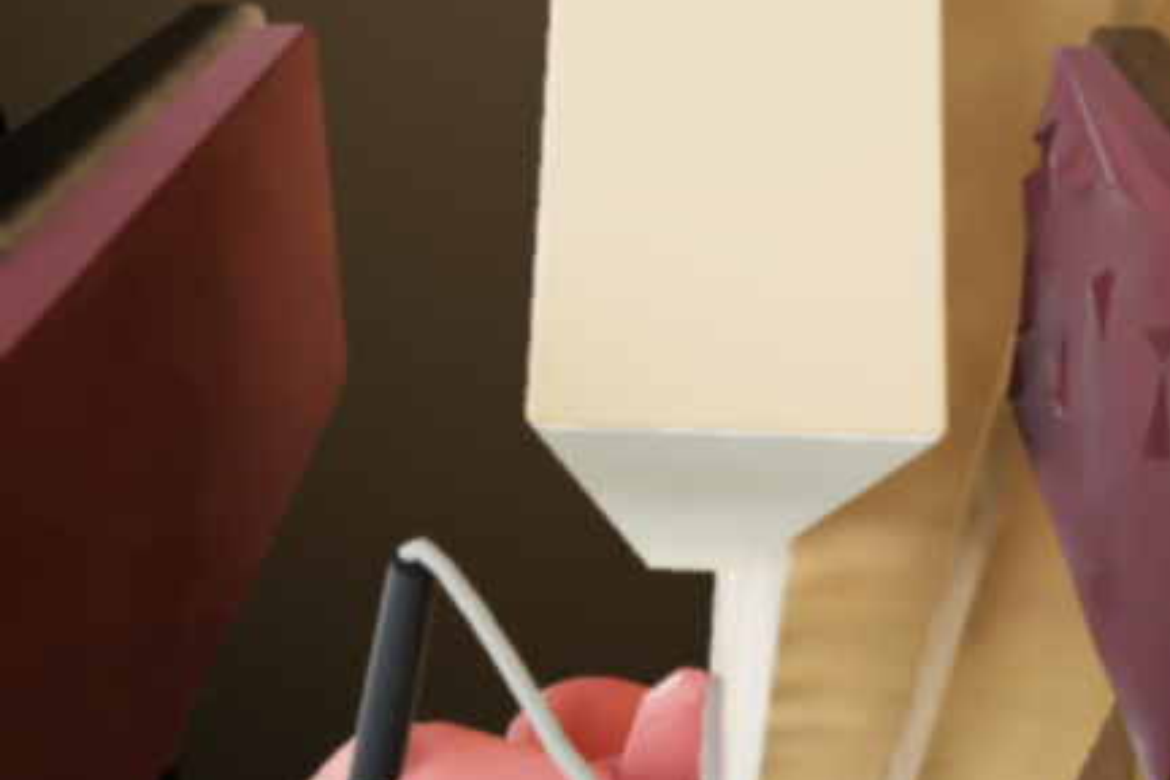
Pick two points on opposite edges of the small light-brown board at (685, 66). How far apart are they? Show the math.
Real size ≈ 1.8 cm
Opposite edges: (547, 66), (941, 66)
Size in the image = 941 - 547 = 394 px
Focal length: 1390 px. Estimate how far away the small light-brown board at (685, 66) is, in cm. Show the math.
Depth = focal length * real size / size in the image = 1390 * 1.8 / 394 = 6.4 cm
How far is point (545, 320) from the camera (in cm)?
6.2
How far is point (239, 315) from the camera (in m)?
0.062
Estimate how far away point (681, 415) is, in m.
0.061
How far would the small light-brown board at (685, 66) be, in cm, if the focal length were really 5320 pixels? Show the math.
Depth = focal length * real size / size in the image = 5320 * 1.8 / 394 = 24.3 cm
